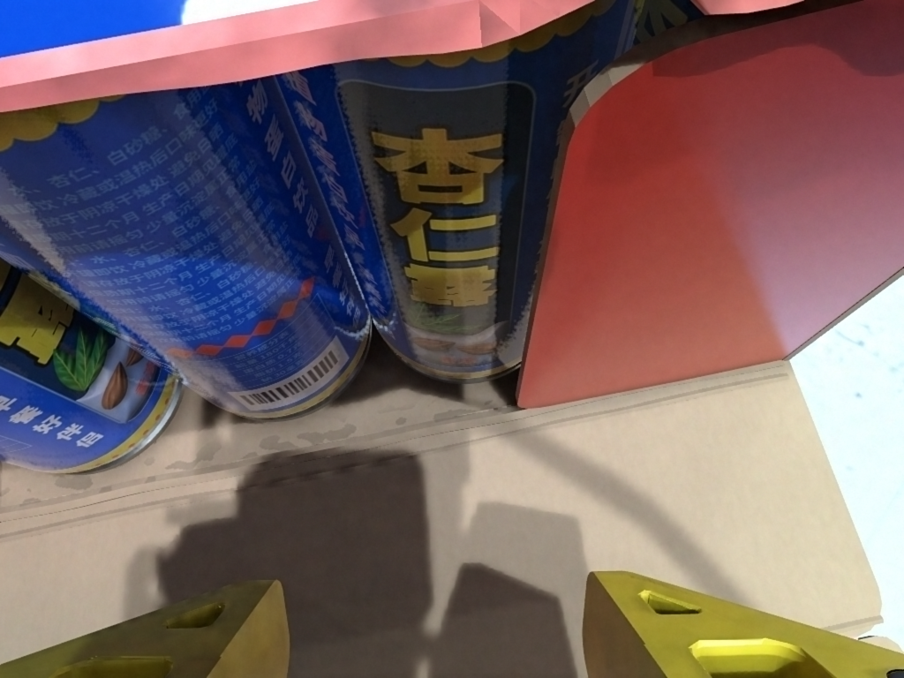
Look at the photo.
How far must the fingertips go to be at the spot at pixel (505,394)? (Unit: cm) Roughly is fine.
9 cm
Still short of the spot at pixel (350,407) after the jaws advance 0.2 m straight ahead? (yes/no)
No
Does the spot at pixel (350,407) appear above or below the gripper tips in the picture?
Above
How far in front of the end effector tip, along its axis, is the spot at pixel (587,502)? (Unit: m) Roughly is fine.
0.07 m
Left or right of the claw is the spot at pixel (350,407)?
Left
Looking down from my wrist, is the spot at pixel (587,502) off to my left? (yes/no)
No
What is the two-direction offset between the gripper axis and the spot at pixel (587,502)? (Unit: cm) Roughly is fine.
Right: 4 cm, down: 3 cm
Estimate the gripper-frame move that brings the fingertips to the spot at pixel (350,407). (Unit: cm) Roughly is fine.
Left: 2 cm, down: 2 cm, forward: 9 cm
